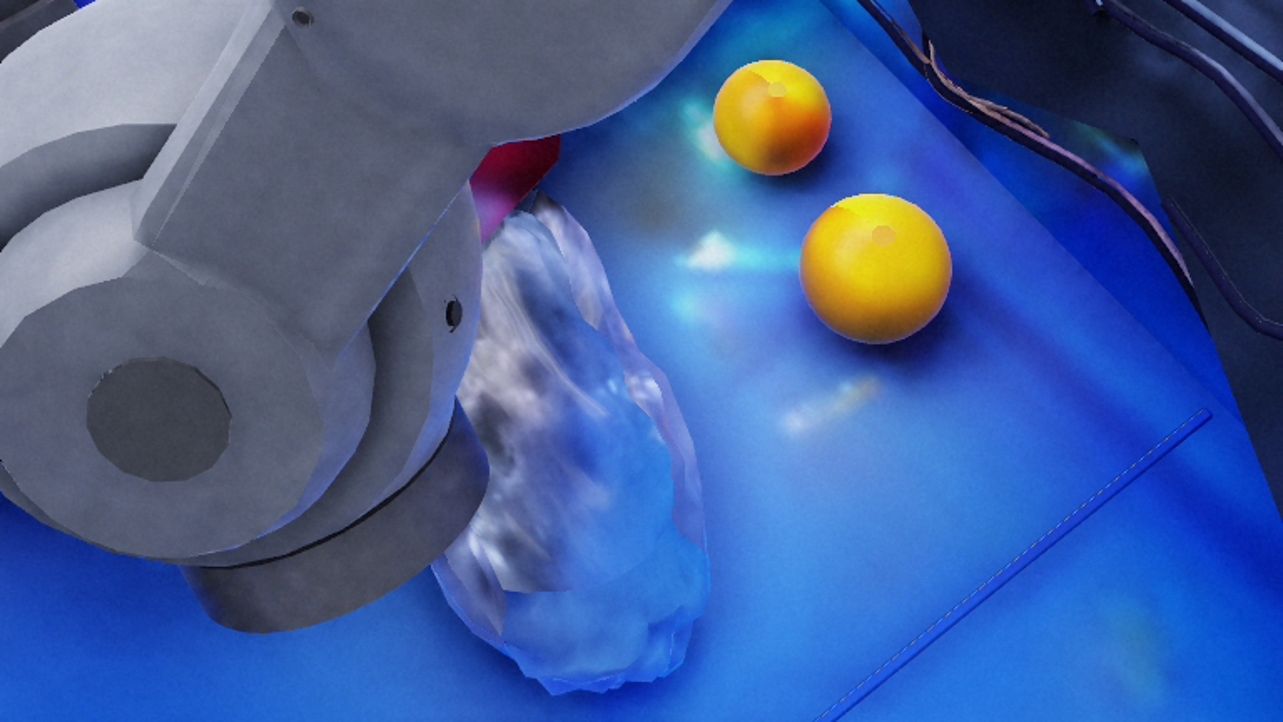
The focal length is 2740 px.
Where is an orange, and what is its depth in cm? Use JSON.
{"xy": [876, 258], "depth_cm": 87.6}
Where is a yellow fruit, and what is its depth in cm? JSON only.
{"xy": [787, 119], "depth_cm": 91.0}
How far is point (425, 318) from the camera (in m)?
0.437
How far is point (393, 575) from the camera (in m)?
0.466
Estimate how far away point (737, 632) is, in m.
0.859
